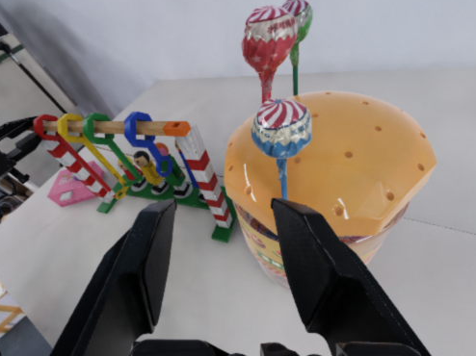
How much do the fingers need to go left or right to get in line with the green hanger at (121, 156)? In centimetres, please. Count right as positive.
-13.0
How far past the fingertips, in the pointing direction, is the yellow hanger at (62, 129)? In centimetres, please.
19.4
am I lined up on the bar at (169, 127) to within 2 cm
No
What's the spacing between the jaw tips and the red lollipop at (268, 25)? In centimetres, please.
8.2
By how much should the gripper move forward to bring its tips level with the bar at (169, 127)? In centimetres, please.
12.5
